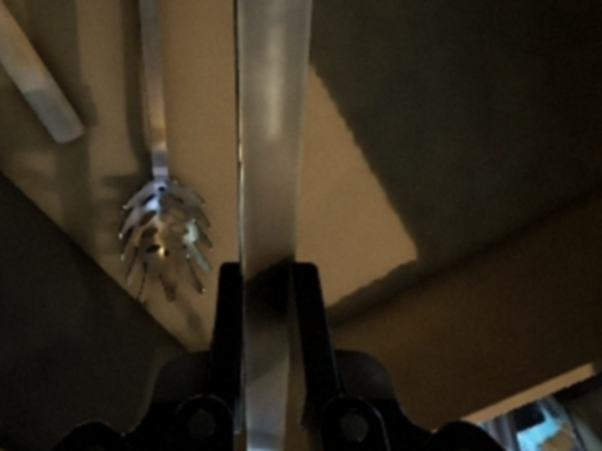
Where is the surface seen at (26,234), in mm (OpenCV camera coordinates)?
(-176, 6, 230)

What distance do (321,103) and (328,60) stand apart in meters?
0.026

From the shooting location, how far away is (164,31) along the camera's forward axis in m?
0.219

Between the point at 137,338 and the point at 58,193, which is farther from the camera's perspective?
the point at 137,338

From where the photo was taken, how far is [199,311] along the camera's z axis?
0.317 meters

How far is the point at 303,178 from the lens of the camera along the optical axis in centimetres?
27.8

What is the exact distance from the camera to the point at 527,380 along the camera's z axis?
247 mm

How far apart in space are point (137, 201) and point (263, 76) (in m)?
0.189

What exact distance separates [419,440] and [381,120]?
0.221 metres

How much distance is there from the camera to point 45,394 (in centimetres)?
18.8

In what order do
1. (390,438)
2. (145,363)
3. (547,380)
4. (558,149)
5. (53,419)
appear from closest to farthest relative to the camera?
1. (390,438)
2. (53,419)
3. (547,380)
4. (145,363)
5. (558,149)

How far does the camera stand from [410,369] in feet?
0.940

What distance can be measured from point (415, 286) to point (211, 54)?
239 millimetres

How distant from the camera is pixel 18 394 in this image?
17.5 centimetres

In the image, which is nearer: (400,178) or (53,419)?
(53,419)

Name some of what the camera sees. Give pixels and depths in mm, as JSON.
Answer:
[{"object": "pasta server", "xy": [161, 159], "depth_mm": 223}]

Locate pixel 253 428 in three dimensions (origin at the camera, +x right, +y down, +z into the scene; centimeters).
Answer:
(-1.6, 6.4, 12.5)

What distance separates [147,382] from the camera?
26.5 cm
